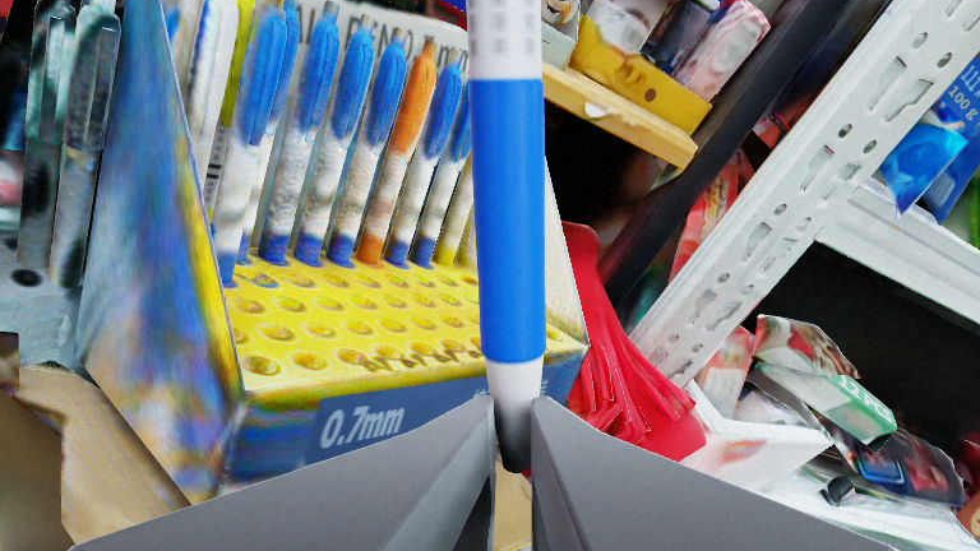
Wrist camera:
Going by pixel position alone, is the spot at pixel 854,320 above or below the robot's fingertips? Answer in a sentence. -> In the photo, the spot at pixel 854,320 is above the robot's fingertips.
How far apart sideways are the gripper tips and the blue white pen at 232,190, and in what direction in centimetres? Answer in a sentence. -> Lining my fingers up with the blue white pen at 232,190 takes a sideways move of 9.3 cm to the left.
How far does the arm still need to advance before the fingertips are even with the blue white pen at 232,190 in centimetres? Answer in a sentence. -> The gripper's remaining advance to be level with the blue white pen at 232,190 is 12.6 cm.
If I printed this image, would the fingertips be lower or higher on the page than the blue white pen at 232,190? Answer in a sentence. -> The fingertips are lower in the image.
